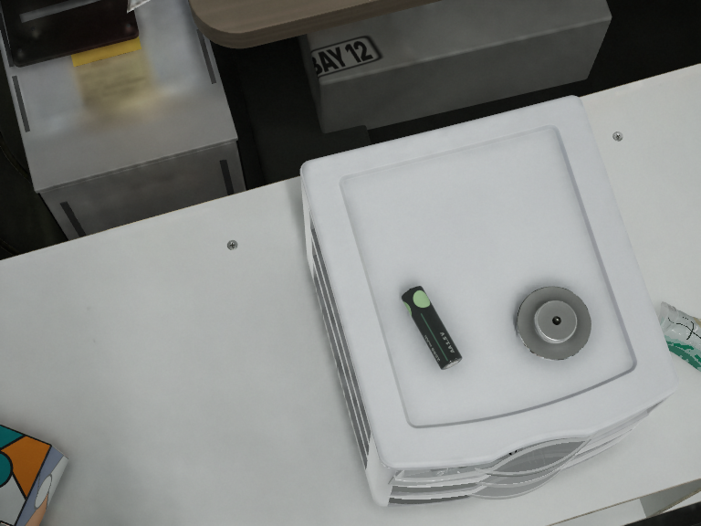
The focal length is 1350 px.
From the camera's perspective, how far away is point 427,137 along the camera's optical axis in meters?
0.821

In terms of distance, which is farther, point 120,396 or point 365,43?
point 365,43

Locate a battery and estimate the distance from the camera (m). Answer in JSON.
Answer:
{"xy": [429, 315], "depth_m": 0.774}

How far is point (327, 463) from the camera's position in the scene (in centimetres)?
93.6

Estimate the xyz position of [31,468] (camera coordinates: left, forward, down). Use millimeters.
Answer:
(208, 877, 134)

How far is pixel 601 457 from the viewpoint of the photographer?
937 millimetres

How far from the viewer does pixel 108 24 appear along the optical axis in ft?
4.941

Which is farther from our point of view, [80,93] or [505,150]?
[80,93]

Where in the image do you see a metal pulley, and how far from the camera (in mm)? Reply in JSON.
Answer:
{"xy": [554, 316], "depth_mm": 772}

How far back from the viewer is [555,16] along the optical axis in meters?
1.716

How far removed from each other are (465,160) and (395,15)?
3.054 ft

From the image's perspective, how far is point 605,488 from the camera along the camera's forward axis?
36.66 inches

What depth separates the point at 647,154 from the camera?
39.54 inches

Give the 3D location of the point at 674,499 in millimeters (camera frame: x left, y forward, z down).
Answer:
(-268, 1115, 196)

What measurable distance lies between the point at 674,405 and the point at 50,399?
440 mm

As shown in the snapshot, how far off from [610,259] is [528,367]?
8.2cm

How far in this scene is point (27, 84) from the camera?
149.2 cm

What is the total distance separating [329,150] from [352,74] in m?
0.165

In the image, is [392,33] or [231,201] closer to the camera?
[231,201]
